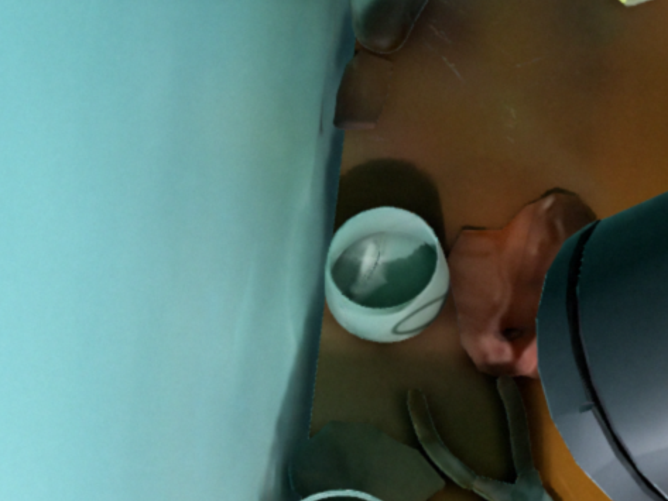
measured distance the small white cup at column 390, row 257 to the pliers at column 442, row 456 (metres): 0.111
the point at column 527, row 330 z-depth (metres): 0.785
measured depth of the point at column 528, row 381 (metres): 0.788
